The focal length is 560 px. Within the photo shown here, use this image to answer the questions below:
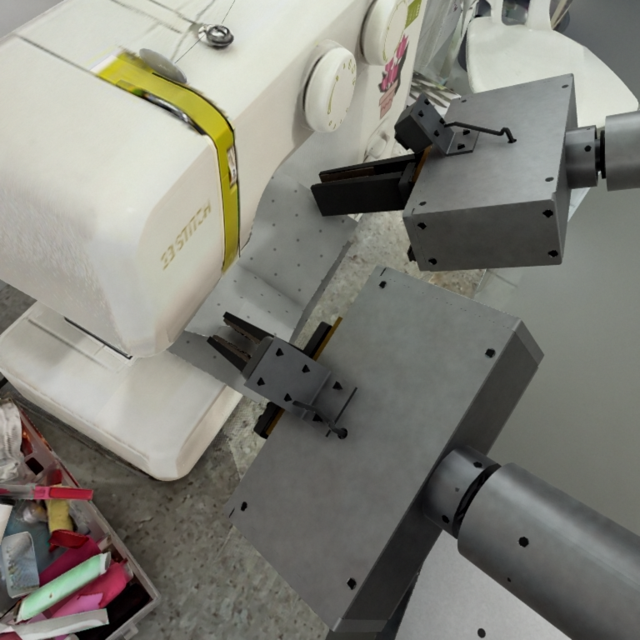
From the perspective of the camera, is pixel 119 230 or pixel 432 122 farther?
pixel 432 122

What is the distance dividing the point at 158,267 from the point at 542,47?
4.744 ft

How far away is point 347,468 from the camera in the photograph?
0.819 ft

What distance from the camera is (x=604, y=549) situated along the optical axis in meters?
0.188

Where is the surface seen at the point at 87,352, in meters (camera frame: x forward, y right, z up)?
(0.395, -0.163, -0.023)

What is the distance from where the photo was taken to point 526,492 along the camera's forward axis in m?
0.211

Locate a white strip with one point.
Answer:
[97, 620]

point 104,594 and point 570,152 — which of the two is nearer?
point 570,152

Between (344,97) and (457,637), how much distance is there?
793 millimetres

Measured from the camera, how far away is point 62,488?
36.9 cm

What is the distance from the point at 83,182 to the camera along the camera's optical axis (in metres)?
0.212

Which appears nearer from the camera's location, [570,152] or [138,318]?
[138,318]

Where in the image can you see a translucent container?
[16, 562]

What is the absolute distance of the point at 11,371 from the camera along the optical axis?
1.259ft

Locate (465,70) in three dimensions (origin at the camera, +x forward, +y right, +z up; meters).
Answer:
(2.009, 0.520, 0.893)

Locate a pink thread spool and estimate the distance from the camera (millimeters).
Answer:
[85, 599], 346 millimeters

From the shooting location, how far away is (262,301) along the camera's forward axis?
0.408 metres

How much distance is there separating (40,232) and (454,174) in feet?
0.749

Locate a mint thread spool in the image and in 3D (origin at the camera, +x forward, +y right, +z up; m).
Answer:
(102, 561), at (0.350, -0.136, -0.150)

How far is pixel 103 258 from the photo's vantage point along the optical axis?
224 mm

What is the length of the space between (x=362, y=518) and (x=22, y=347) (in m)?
0.279
